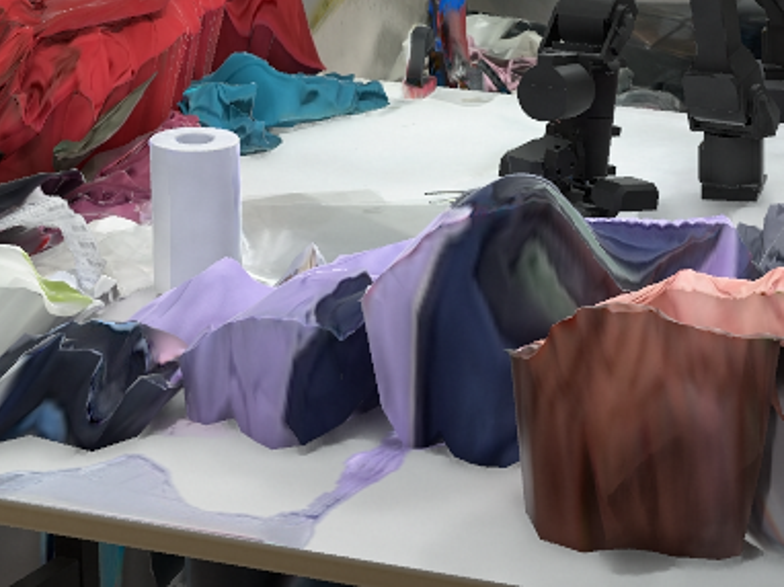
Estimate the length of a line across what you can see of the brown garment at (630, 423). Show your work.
Actual span ~ 21.1 cm
Edges: (608, 549), (651, 306)
Span in the image = sqrt((651 - 608)**2 + (549 - 306)**2) = 247 px
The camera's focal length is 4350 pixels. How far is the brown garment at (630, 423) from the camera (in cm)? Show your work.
Depth = focal length * actual span / span in the image = 4350 * 21.1 / 247 = 371.6 cm
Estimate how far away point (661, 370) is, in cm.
367.7
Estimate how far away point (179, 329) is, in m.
4.211
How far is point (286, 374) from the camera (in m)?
3.984
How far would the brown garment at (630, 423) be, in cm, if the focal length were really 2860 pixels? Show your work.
Depth = focal length * actual span / span in the image = 2860 * 21.1 / 247 = 244.3 cm
